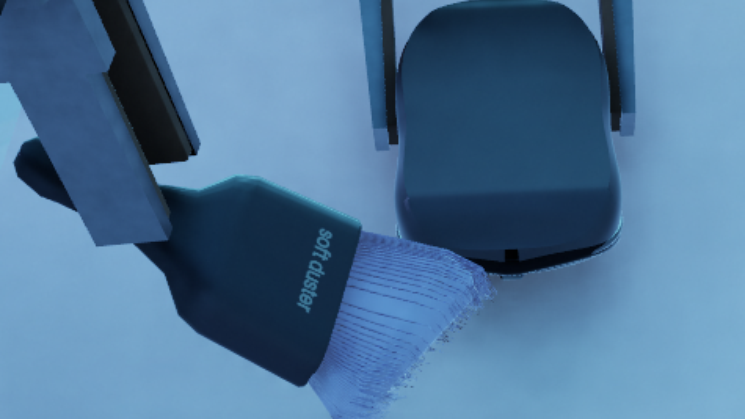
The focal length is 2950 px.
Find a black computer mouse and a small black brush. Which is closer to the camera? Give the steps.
Black computer mouse: at (516, 129), depth ≈ 75.6 cm
Small black brush: at (254, 264), depth ≈ 61.6 cm
Depths: 61.6 < 75.6
Closer: small black brush
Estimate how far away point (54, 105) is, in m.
0.58
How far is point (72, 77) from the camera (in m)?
0.57
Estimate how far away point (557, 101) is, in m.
0.77
